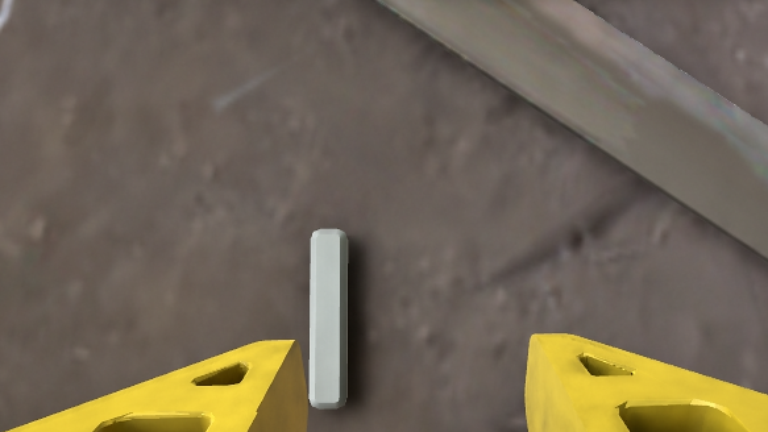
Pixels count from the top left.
Should the end effector go left or right so it's aligned with the point at (472,27)?

right

depth of the white chalk stick @ (327,265)

0.145 m

is the white chalk stick @ (327,265) left of the jaws

yes

Sideways move to line up with the long thin brown bar @ (553,48), please.

0.030 m to the right

hand lined up w/ the point at (353,311) to within 0.05 m?

yes

Would a 0.17 m advance of the TCP along its approach vector fall short of the point at (472,27)?

no

How distant is the point at (137,69) from the gripper fingertips?

0.097 m

How far does the arm still need to advance before the fingertips are even with the long thin brown bar @ (553,48)?

0.077 m

